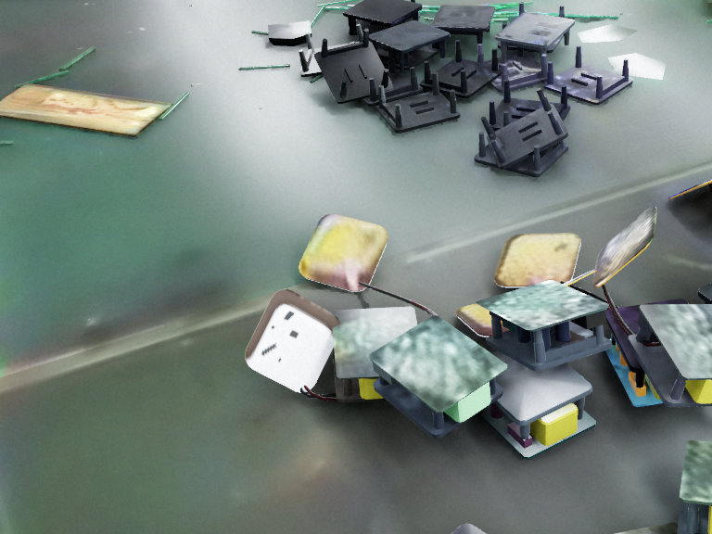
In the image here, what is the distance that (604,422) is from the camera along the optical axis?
52.7 cm

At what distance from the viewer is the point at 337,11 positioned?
925mm

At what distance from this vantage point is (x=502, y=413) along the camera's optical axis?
1.739 ft

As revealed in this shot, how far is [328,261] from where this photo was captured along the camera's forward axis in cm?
63.2

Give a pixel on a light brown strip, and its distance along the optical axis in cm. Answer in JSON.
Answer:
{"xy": [55, 106], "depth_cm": 83.0}

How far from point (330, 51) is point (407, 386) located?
0.358m

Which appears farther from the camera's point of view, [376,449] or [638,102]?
[638,102]

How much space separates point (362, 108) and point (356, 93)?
11mm

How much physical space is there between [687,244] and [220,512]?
282 mm

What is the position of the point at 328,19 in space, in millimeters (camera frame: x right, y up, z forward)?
(-20, 185, 915)

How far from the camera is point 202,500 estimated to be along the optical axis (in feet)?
1.679

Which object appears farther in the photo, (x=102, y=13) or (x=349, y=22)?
(x=102, y=13)

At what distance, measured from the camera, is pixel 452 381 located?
0.499m

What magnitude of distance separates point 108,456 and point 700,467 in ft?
0.827

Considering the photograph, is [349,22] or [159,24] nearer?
[349,22]

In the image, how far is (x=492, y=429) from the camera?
20.87 inches

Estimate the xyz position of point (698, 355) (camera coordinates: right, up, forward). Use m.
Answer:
(0.137, -0.035, 0.491)

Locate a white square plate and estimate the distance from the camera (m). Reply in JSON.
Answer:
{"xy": [306, 331], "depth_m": 0.553}

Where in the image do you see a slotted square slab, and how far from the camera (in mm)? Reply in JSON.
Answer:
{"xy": [402, 114], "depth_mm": 771}

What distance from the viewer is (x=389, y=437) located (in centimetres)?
53.2
